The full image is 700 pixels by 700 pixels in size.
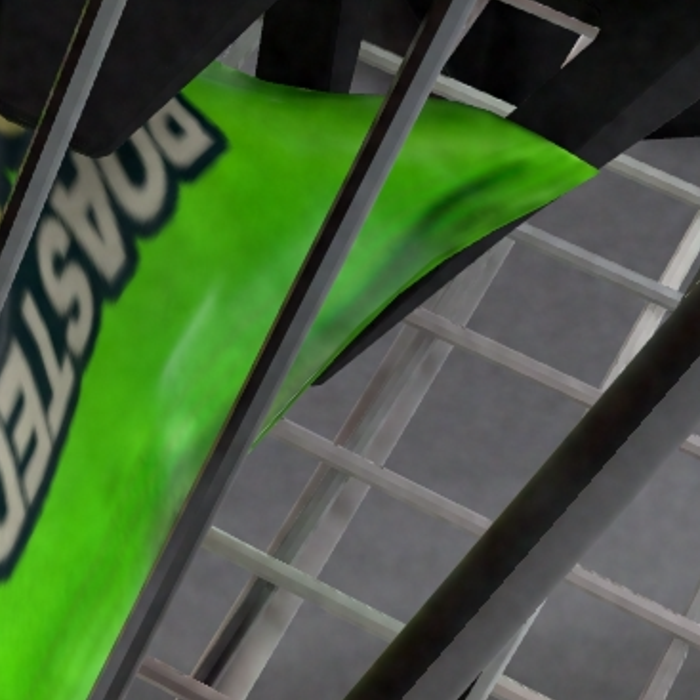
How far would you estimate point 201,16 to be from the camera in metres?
0.46

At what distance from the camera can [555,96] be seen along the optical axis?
552mm

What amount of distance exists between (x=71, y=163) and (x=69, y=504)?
0.126 feet

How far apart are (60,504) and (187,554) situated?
0.392 ft

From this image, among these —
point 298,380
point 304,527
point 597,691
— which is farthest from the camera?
point 597,691

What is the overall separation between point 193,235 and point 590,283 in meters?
0.52

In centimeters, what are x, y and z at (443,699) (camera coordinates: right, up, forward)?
(0.8, -2.8, 35.6)

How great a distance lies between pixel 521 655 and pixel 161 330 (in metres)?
0.45

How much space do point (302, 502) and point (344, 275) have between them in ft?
0.21

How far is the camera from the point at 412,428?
96.7 cm

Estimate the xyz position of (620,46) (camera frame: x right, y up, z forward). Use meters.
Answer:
(0.034, 0.038, 0.553)

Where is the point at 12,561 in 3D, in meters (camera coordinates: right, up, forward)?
(-0.037, -0.023, 0.480)

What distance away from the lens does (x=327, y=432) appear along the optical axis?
961 mm

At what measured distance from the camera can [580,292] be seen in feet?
3.34

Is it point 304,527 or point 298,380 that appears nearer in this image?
point 298,380

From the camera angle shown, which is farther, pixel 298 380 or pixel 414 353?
pixel 414 353

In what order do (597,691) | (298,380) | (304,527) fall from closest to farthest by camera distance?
1. (298,380)
2. (304,527)
3. (597,691)

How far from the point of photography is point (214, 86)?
20.32 inches

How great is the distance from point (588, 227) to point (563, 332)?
0.146 feet

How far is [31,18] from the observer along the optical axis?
465mm

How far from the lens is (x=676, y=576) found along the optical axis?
3.136ft

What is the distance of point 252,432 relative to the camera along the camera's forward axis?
0.36 meters

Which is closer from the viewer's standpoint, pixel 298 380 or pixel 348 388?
pixel 298 380
